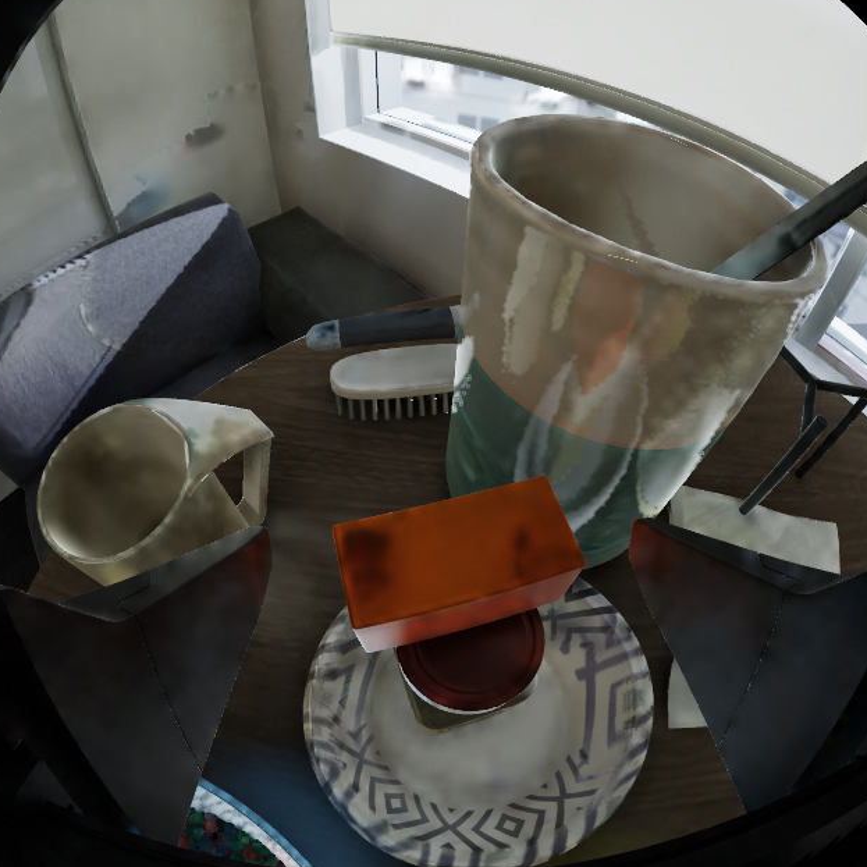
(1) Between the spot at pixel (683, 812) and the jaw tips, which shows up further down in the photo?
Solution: In the photo, the spot at pixel (683, 812) appears further down.
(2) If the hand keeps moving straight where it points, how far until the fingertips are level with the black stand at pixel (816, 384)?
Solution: About 110mm along the axis.
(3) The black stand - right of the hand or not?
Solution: yes
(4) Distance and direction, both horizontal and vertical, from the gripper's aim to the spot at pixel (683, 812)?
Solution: That's 124mm to the right and 179mm down.
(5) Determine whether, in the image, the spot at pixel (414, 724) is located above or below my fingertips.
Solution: The spot at pixel (414, 724) appears below the fingertips in the image.
